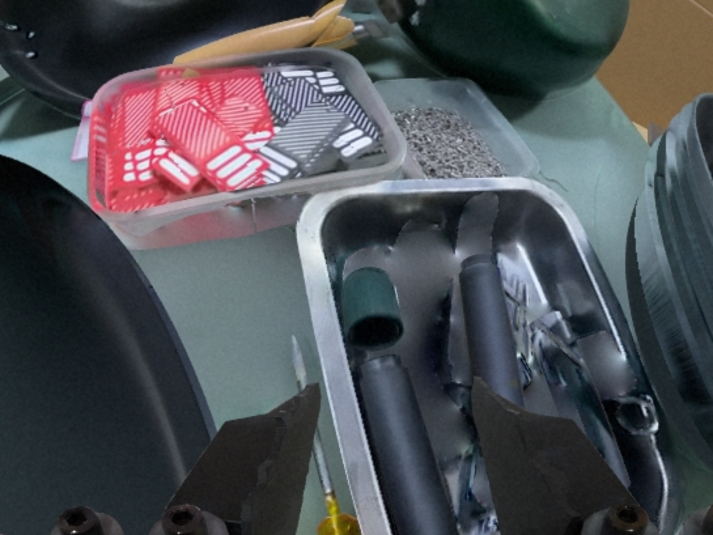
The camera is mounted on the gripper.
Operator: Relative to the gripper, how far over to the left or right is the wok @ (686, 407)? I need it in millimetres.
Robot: Right by 170 millimetres.
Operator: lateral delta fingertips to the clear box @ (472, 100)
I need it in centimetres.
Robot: Right by 7.1 centimetres.
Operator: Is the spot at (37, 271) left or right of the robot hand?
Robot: Left.
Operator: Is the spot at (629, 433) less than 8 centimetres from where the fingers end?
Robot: No.
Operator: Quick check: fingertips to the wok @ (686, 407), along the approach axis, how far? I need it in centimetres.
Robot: Approx. 8.4 centimetres.
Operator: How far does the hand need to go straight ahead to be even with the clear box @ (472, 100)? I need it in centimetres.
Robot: Approx. 26.6 centimetres.
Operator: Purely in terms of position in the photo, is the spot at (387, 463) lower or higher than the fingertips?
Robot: Lower.
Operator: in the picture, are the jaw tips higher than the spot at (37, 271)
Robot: No.
